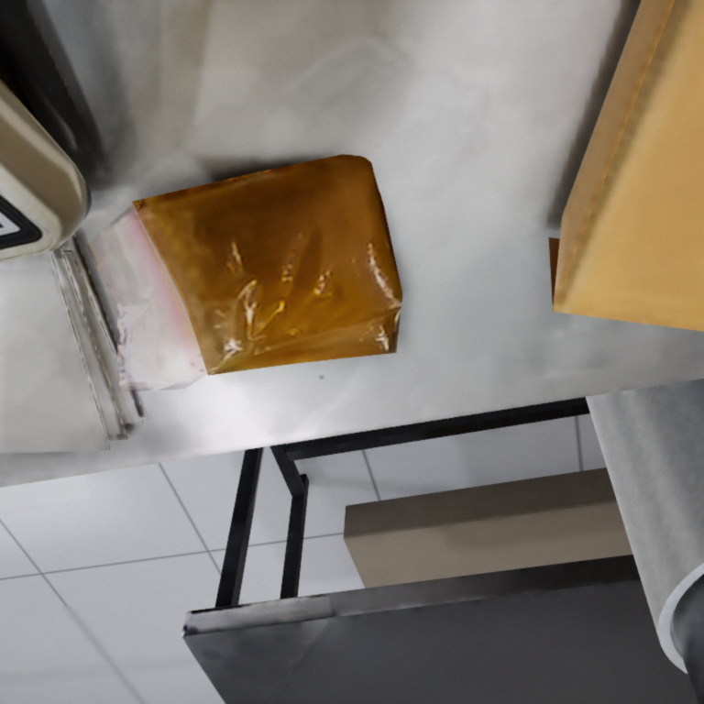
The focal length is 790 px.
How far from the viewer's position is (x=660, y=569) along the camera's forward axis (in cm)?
47.4

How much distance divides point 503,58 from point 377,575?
153.3 cm

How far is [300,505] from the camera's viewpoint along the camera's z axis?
1.550m

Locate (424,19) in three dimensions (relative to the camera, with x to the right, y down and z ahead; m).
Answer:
(0.022, -0.100, 0.238)

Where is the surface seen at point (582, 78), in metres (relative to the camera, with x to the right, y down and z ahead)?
(0.072, -0.085, 0.247)

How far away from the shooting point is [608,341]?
1.016ft

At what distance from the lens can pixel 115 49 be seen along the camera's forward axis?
0.809 feet

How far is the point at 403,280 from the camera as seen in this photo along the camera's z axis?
0.970 ft

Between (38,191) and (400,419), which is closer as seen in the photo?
(38,191)

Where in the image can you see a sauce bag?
[296,273]

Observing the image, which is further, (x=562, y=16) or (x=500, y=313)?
(x=500, y=313)

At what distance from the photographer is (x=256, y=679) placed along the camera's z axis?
3.617ft

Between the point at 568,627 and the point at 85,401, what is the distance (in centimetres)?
84.9

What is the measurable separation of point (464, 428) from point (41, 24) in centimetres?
126.2

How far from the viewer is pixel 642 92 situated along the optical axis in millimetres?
197

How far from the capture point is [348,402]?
0.334 metres

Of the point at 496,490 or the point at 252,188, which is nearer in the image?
the point at 252,188

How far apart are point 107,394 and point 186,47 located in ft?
0.486
